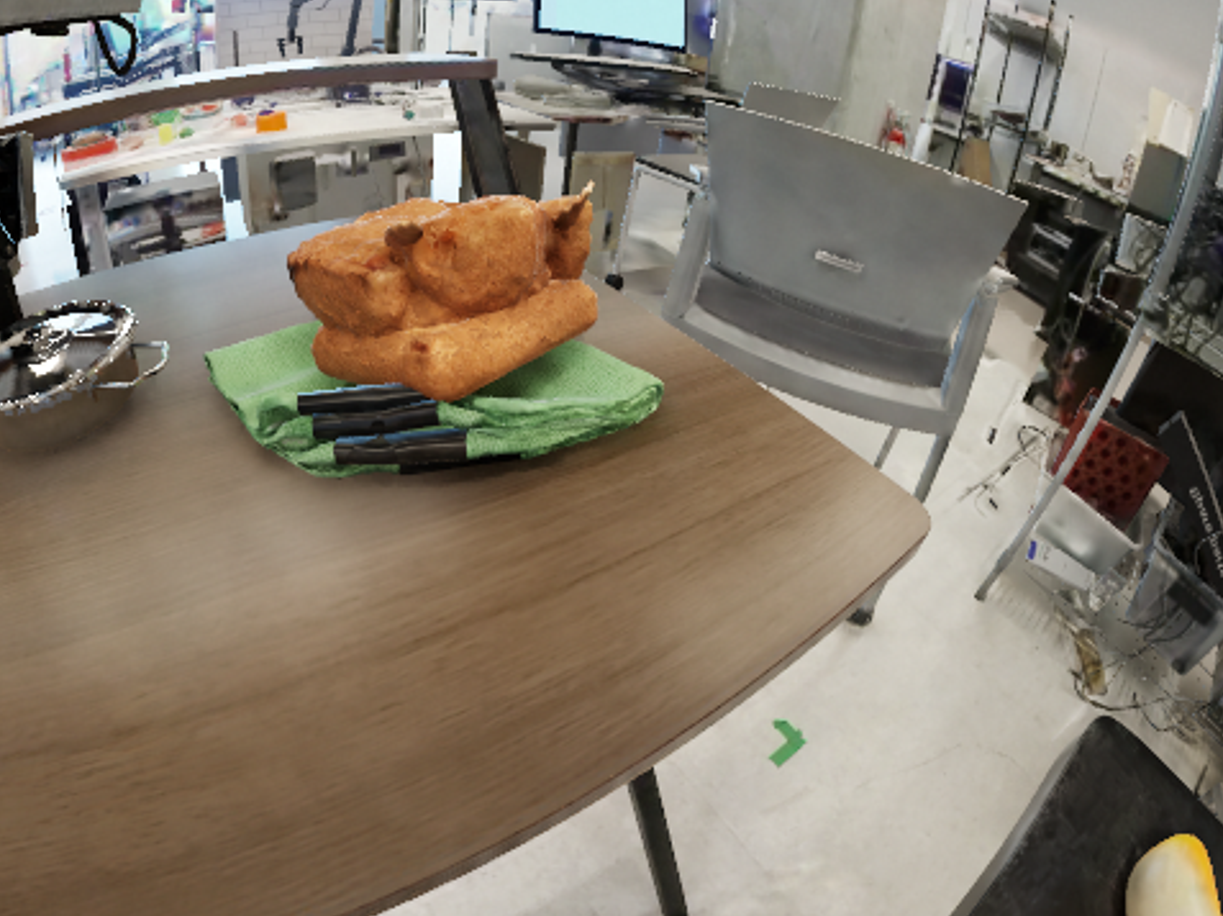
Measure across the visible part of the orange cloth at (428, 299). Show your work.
Physical size ≈ 11.8 cm
Endpoints: (310, 310), (589, 286)
Apparent size = √((589 - 310)² + (310 - 286)²) = 280 px
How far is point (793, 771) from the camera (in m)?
0.80
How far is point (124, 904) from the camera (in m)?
0.09
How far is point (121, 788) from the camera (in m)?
0.12
